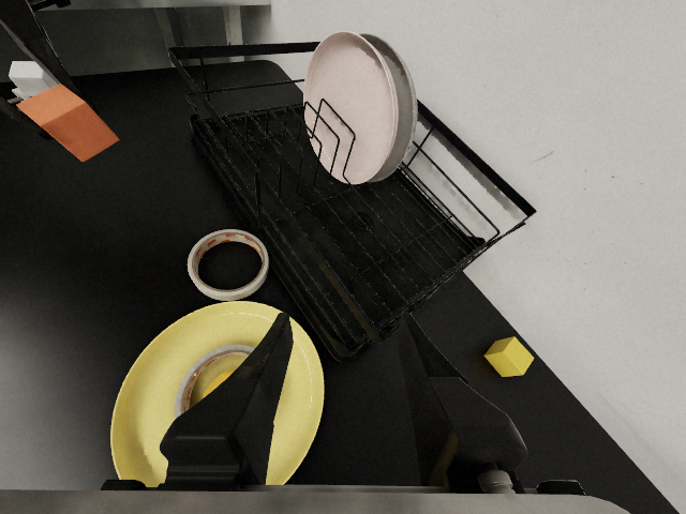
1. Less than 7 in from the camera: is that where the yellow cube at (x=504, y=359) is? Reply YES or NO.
NO.
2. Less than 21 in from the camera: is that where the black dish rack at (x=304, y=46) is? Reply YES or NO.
YES.
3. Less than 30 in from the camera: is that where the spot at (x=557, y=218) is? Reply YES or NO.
YES.
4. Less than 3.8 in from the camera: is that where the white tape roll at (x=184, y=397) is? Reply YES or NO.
NO.
